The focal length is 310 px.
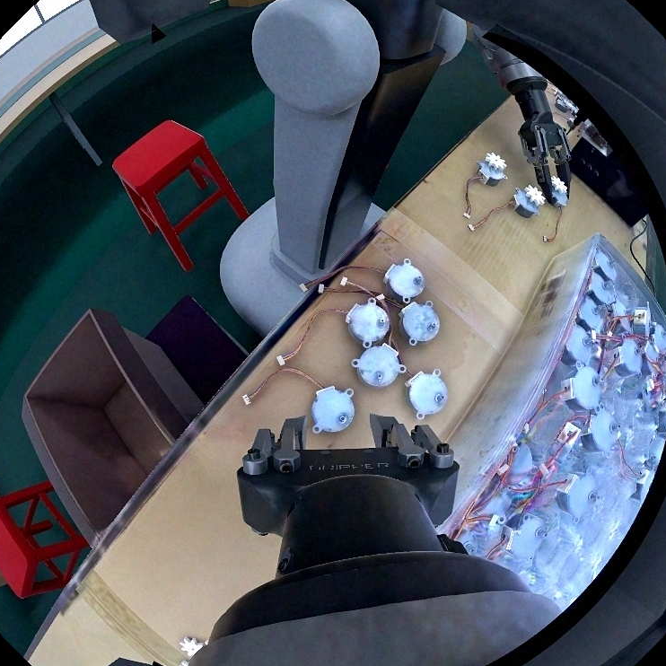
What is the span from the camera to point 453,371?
290mm

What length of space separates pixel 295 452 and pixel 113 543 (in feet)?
1.033

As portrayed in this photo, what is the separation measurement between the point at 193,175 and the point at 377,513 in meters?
1.453

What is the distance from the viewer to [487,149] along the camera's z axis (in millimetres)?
390

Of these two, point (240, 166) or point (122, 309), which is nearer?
point (122, 309)

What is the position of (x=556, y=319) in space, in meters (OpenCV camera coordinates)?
(0.213, -0.014, 0.239)

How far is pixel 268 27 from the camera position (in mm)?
180

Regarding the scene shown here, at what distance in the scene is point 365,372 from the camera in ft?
0.888

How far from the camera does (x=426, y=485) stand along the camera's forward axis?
0.102 m

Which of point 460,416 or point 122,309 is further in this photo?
point 122,309

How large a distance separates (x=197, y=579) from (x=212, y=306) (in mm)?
998

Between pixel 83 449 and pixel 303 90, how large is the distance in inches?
26.52

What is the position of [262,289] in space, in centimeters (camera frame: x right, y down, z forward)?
(-19.3, -11.9, 82.3)

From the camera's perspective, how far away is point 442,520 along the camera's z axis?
0.105 m

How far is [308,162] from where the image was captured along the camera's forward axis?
0.389m

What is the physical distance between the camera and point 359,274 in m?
0.317

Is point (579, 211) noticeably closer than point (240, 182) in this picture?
Yes
